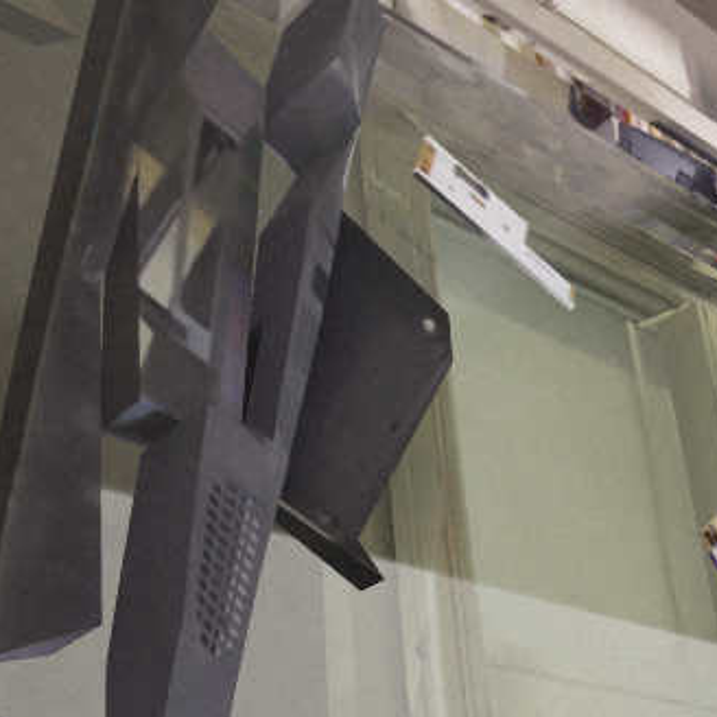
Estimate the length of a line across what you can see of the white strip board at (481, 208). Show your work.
Physical span ~ 14.8 cm
Endpoints: (419, 154), (574, 290)
Apparent span = sqrt((574 - 419)**2 + (290 - 154)**2) = 206 px
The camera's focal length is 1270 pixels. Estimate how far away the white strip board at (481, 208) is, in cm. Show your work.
Depth = focal length * physical span / apparent span = 1270 * 14.8 / 206 = 91.2 cm
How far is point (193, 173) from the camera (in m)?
0.648
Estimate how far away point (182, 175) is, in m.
0.641
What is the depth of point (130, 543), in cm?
55.9
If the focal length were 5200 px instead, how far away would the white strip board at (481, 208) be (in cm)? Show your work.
Depth = focal length * physical span / apparent span = 5200 * 14.8 / 206 = 373.6 cm
